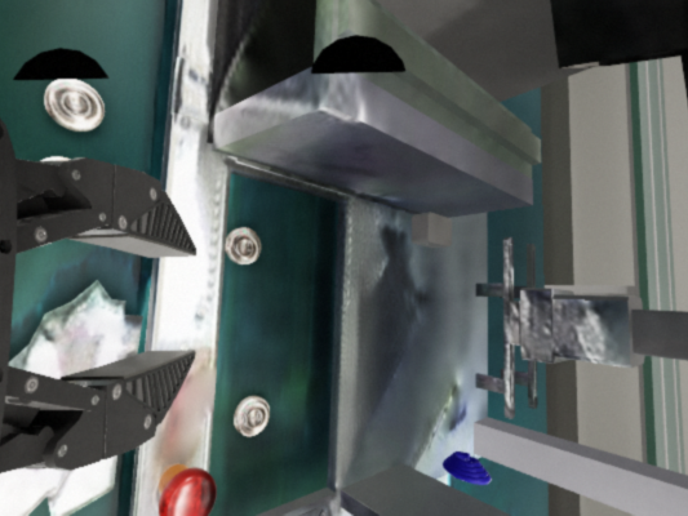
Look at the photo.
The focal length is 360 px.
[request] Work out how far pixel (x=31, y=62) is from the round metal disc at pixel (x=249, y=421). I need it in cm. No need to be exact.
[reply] 35
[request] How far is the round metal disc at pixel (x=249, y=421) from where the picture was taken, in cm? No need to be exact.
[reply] 33
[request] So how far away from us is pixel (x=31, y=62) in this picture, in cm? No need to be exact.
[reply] 2
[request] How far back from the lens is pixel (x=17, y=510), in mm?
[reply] 199
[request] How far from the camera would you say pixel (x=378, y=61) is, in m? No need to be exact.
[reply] 0.02
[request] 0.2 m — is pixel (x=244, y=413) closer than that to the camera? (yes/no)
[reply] no
